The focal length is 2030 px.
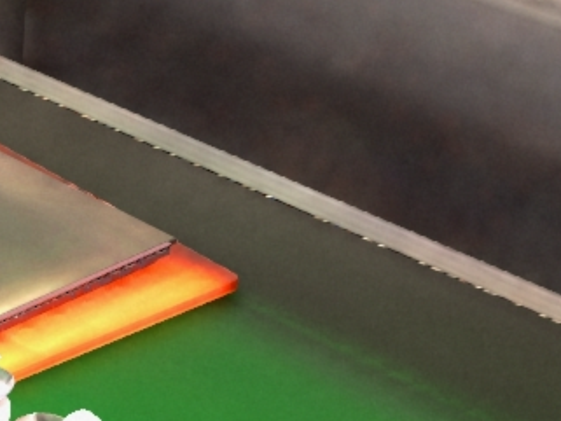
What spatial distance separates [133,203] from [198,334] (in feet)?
0.738

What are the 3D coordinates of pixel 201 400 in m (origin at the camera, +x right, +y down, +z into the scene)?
(-0.058, 0.140, 1.490)

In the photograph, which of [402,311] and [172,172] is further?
[172,172]

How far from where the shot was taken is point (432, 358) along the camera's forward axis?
1.581 metres

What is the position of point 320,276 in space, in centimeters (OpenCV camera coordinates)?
(3.3, 5.5, 168.2)

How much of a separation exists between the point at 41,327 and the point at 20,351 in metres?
0.040

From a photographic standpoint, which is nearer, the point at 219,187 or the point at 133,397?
the point at 133,397

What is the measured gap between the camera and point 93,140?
187.2 cm

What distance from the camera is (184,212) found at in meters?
1.761

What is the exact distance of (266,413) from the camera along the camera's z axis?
1.485 metres

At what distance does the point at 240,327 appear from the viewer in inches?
62.70

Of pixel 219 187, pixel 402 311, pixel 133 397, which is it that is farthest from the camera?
pixel 219 187

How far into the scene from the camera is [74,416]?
115.1 cm

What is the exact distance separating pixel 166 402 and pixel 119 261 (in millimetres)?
160

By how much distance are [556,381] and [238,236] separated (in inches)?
12.37

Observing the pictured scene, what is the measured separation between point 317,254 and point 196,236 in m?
0.103

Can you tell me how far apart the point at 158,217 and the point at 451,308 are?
0.270 m

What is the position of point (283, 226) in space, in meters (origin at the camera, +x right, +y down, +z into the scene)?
(0.003, 0.014, 1.757)

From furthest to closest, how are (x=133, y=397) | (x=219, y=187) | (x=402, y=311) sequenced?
1. (x=219, y=187)
2. (x=402, y=311)
3. (x=133, y=397)

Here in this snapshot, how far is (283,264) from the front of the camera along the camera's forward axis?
169.4 cm

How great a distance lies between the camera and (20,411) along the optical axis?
1.451m

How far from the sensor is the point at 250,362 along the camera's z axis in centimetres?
154.7
